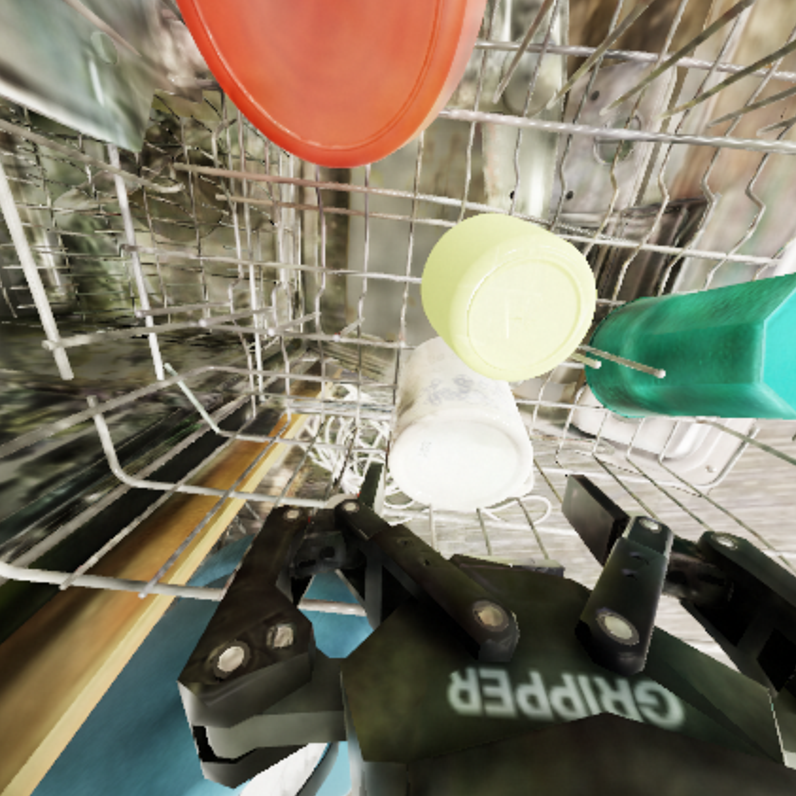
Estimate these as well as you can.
The dishwasher dish rack at <36, 55> sits on which side of the fingers, left or right? Left
Tell me the up/down offset of the dishwasher dish rack at <36, 55> relative to the end effector's line of sight in the wrist image. Up: 7.0 inches
How far apart are the jaw tips and the white mug? About 0.8 inches
Find how much the point at <577, 146> is above or below the end effector axis, per the wrist camera. Up: 8.9 inches
teleop check: sideways distance from claw to the point at <131, 770>? Left: 11.0 inches
Compute the depth of the dishwasher dish rack at <36, 55> in camera coordinates. About 5.0 inches
How far left or right should I steer the arm to line up with the point at <577, 146>? Right: 4.5 inches
